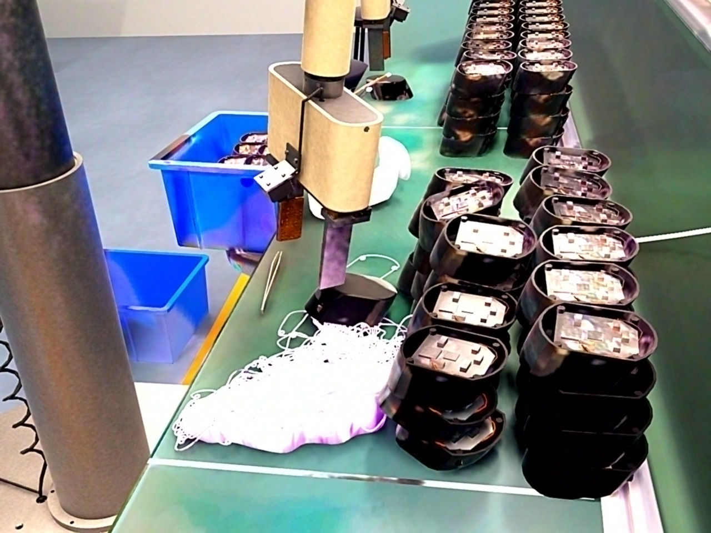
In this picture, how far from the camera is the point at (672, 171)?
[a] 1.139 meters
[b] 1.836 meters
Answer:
a
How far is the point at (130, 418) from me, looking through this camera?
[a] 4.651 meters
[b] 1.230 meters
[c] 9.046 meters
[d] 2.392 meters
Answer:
b
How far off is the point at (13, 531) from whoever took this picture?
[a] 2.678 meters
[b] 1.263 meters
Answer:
b
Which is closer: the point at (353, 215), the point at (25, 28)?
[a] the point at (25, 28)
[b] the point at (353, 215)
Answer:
b
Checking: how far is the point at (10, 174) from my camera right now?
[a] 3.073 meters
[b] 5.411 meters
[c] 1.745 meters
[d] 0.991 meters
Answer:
d
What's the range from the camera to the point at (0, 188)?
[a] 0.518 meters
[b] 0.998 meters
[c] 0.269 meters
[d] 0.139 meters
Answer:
b
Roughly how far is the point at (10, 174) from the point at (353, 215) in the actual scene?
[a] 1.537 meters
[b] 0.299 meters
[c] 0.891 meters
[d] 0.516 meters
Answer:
d
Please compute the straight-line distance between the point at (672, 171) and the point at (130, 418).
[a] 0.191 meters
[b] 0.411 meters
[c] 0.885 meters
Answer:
c
